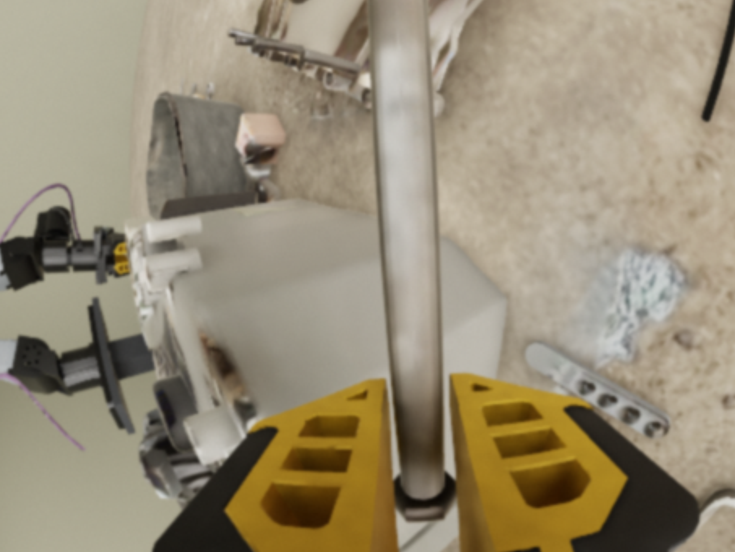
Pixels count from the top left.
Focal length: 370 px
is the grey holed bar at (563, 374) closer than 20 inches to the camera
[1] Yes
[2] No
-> 1
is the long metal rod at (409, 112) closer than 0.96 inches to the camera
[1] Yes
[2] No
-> 2
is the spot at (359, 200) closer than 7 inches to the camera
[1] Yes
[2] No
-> 2
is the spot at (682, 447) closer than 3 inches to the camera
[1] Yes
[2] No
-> 2
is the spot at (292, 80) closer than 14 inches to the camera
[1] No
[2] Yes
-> 1
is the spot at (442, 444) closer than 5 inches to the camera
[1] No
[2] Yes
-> 2
